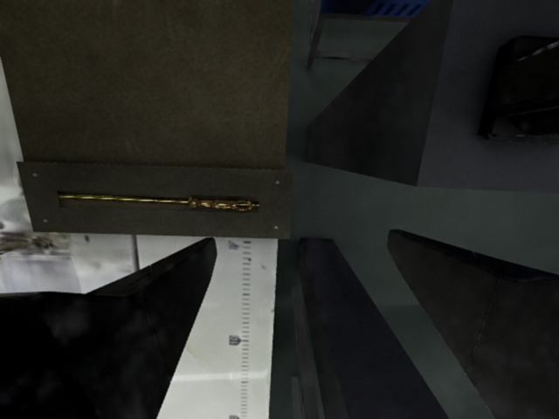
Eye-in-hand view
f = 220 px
How far is the bin stand at (x=317, y=24) beyond the olive slotted strip at (x=48, y=214) as seen from the camera (millimeters)? Answer in JSON. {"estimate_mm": 352}
Is it the case that the spot at pixel (x=392, y=314) lies farther from the camera than the spot at pixel (x=203, y=40)? Answer in JSON. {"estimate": true}
I need to know: is the spot at pixel (x=369, y=85) nearer the camera than the spot at pixel (x=86, y=300) is? Answer in JSON. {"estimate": false}
Estimate how far the spot at pixel (x=392, y=314) lies from the spot at pixel (x=105, y=369) in the physical scene. (in millimeters) Answer in JSON. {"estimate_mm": 1232}
distance from camera to the spot at pixel (x=394, y=146) (millimeters)? Answer in JSON. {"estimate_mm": 211}
Report the depth value at the spot at pixel (x=403, y=147). (in millimeters) Answer in JSON. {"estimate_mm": 195}
